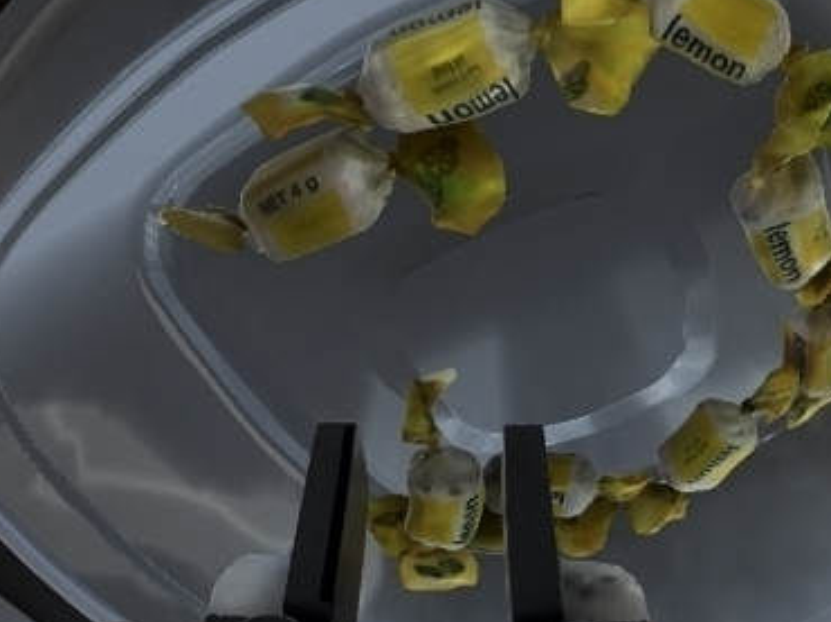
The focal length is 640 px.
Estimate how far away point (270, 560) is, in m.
0.083
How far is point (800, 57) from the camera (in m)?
0.085
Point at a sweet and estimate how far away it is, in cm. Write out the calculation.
Position in the image: (436, 474)
Edges: (406, 484), (482, 486)
Size in the image = sqrt((482 - 406)^2 + (486 - 484)^2) = 76 px
True size ≈ 1.6 cm
Distance from the camera = focal length * true size / size in the image = 640 * 1.6 / 76 = 13.5 cm
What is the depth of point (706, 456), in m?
0.126
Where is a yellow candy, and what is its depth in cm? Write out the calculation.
Position in the image: (452, 167)
Edges: (321, 134), (336, 242)
Size in the image = sqrt((336 - 321)^2 + (242 - 134)^2) = 109 px
True size ≈ 1.6 cm
Distance from the camera = focal length * true size / size in the image = 640 * 1.6 / 109 = 9.4 cm
